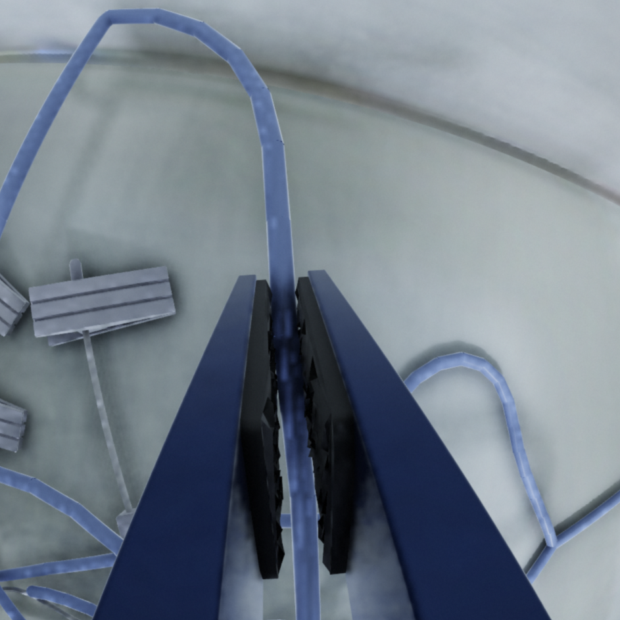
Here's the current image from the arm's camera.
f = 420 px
depth of the blue tubing @ (x=296, y=432)
Give it in cm.
approximately 8.0 centimeters
Estimate the camera's range to point (x=373, y=473). Give it in cm.
approximately 3.0 centimeters
What depth does the camera see point (x=33, y=142) at in cm?
approximately 9.0 centimeters
I'd like the distance from the camera to point (x=237, y=50). Give it in cm.
approximately 9.7 centimeters
